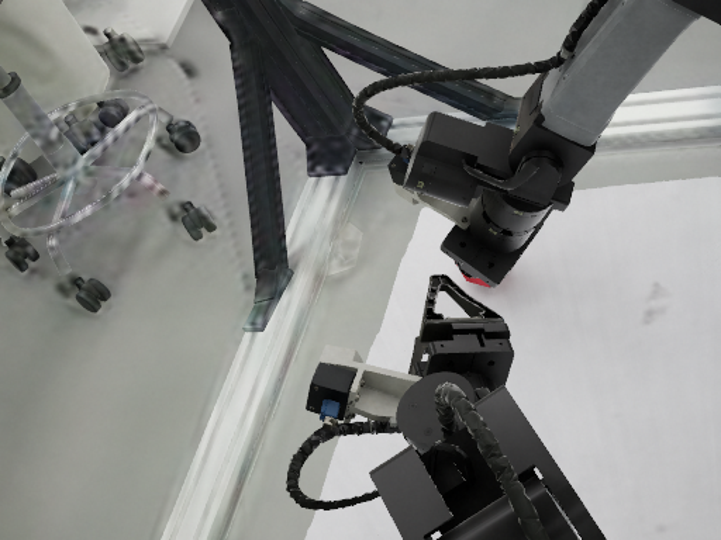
(1) Where along the depth axis is the point at (58, 467), counting from the camera? Answer in m. A rough figure will do. Digits only.
Solution: 2.7
(2) Measure the straight-line distance from the point at (548, 96) to the point at (196, 72). Answer in m. A rough figure will do. Digits only.
Solution: 2.0
(3) Give me the range from the camera to the point at (548, 96). Answer in m. A rough figure will do. Digits only.
Solution: 1.3
(4) Depth estimate for the point at (128, 468), please. Answer in m. A rough figure will do. Digits only.
Solution: 2.6
(5) From where the camera stands, is the point at (95, 350) or the point at (196, 72) closer?
Solution: point at (95, 350)
(6) Depth estimate for the point at (187, 107), please. Answer in m. A rough figure will do. Digits only.
Solution: 3.2
(7) If I'm looking through this camera, how far away is the point at (140, 238)? Answer in m. A rough figure will do. Digits only.
Solution: 3.0
